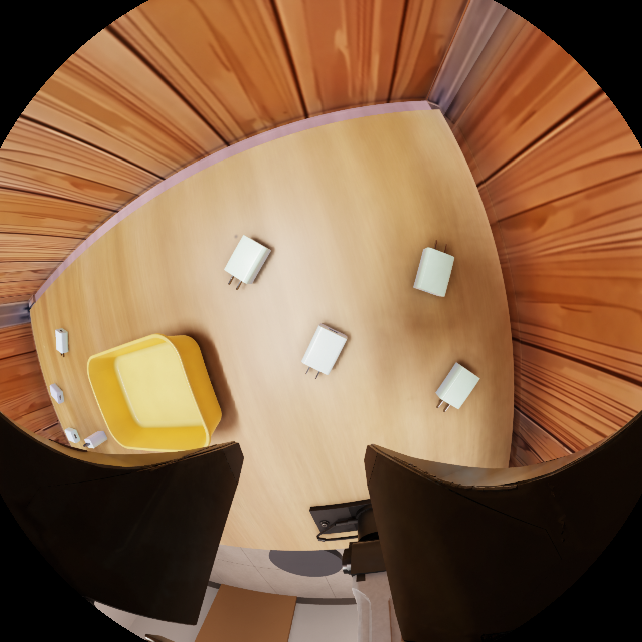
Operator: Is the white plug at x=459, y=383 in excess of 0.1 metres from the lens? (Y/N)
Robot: Y
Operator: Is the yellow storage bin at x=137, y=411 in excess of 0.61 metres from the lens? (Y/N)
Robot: N
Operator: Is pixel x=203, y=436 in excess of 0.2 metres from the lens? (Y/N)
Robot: Y
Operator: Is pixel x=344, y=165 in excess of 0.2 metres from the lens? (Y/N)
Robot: Y
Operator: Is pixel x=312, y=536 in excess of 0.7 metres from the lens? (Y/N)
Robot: N
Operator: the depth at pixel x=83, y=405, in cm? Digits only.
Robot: 38.0
